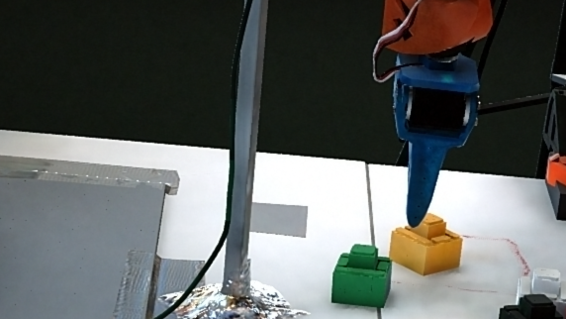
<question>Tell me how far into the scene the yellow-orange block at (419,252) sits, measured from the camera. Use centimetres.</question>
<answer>155 centimeters from the camera.</answer>
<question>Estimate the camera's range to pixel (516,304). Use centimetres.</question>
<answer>It's 150 centimeters away.</answer>
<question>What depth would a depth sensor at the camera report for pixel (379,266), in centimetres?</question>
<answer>Close to 150 centimeters.</answer>
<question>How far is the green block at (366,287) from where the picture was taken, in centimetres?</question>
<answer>About 149 centimeters from the camera.</answer>
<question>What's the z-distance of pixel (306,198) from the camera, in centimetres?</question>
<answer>About 166 centimeters from the camera.</answer>
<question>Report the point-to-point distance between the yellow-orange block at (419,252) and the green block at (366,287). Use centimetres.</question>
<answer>7 centimeters</answer>
